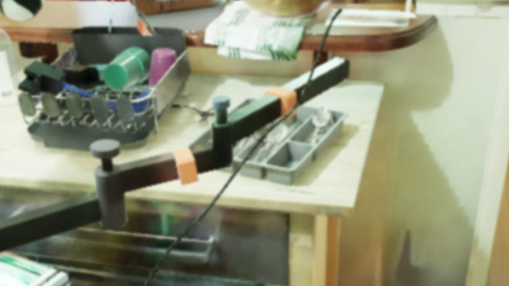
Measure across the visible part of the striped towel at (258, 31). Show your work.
True span ≈ 24.7 cm
Opposite edges: (208, 24), (301, 38)
Apparent span = √((301 − 208)² + (38 − 24)²) = 94 px
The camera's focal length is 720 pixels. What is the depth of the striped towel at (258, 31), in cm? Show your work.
Distance from the camera = focal length × true span ÷ apparent span = 720 × 24.7 ÷ 94 = 189.2 cm
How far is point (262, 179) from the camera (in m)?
1.47
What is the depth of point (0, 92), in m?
1.88
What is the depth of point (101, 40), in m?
1.84
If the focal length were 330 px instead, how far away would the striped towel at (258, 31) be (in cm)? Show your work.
Distance from the camera = focal length × true span ÷ apparent span = 330 × 24.7 ÷ 94 = 86.7 cm
